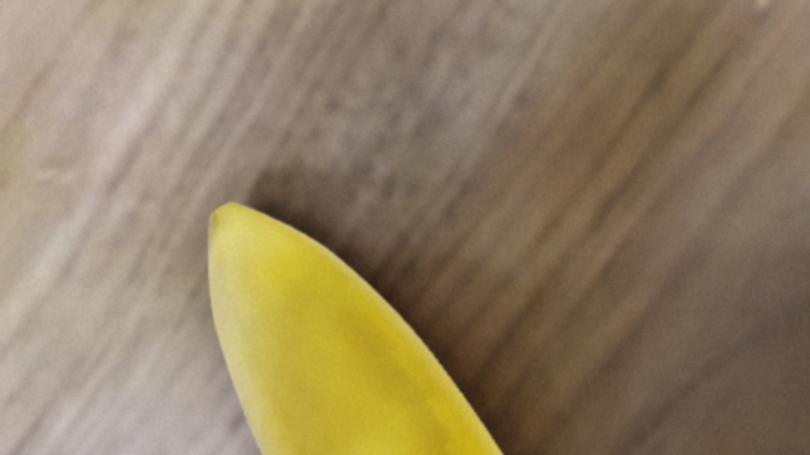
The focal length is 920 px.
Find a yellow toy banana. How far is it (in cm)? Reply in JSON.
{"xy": [355, 403], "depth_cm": 13.2}
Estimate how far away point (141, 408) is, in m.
0.163
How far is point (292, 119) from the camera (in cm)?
16.5
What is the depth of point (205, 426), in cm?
16.3
